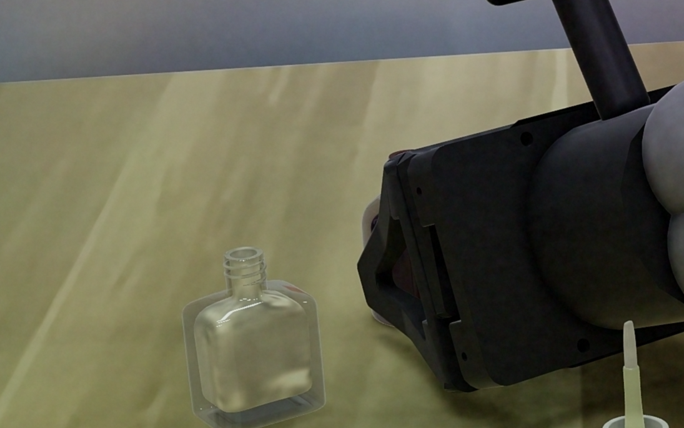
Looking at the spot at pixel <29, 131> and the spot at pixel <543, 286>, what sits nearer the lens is the spot at pixel <543, 286>.
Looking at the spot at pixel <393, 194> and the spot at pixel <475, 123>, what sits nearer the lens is the spot at pixel <393, 194>.
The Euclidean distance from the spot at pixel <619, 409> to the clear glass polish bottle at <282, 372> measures 3.7 inches.
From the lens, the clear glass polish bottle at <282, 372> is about 25.5 inches away.
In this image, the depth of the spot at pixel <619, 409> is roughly 25.3 inches.
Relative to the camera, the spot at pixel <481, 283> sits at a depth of 23.9 inches.
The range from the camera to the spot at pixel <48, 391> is 27.1 inches.
